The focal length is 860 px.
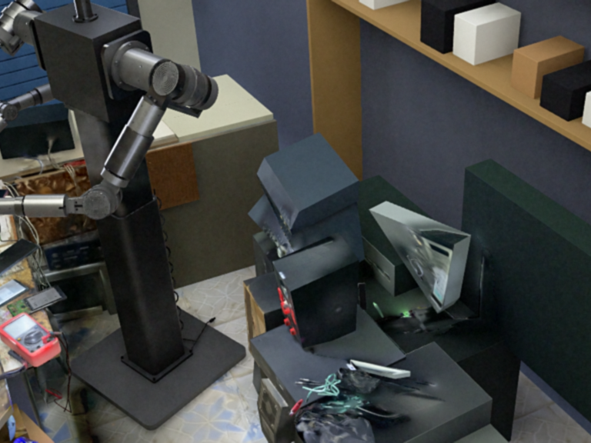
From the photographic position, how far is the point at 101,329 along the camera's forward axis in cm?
337.9

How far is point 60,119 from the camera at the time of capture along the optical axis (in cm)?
311.8

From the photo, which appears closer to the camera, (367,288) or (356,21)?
(367,288)

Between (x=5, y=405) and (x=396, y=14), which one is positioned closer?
(x=5, y=405)

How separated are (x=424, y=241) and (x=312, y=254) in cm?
38.7

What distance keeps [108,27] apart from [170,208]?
1.088m

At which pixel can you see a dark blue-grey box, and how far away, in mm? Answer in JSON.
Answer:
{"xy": [308, 199], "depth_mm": 2424}

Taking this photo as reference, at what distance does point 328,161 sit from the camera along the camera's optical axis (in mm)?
2607

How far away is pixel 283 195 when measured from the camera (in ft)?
8.147

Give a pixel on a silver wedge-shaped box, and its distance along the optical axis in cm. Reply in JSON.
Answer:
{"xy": [446, 257], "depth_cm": 247.2}

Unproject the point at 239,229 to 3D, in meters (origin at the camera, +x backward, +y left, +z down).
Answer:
(-3.523, 0.229, 0.033)

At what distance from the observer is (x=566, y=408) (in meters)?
2.876

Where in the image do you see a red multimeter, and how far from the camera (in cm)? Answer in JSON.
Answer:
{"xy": [42, 351], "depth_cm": 218.2}

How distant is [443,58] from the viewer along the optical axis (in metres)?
2.486

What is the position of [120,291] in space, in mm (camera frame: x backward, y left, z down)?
(-2935, 598, 238)

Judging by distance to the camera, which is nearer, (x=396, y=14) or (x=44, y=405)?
(x=396, y=14)

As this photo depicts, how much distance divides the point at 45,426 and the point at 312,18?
174.1 cm

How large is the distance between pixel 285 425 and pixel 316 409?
197 mm

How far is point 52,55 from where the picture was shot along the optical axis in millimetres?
2480

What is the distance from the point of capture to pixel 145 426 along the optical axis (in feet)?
9.607
